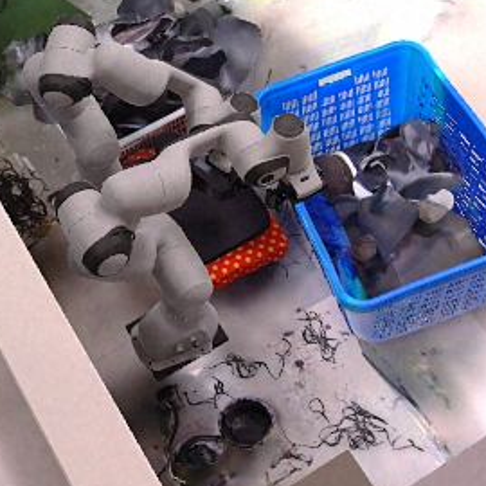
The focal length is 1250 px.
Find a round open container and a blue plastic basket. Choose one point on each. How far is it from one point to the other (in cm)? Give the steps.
Round open container: at (249, 422), depth: about 317.9 cm
Blue plastic basket: at (416, 71), depth: about 343.5 cm
Offset across the image: about 100.9 cm
Depth offset = 343.5 - 317.9 = 25.6 cm
Distance = sqrt(offset across the image^2 + depth offset^2) = sqrt(100.9^2 + 25.6^2) = 104.1 cm
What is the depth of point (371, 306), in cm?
294.1
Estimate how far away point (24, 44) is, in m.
3.745
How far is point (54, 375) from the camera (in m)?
2.133
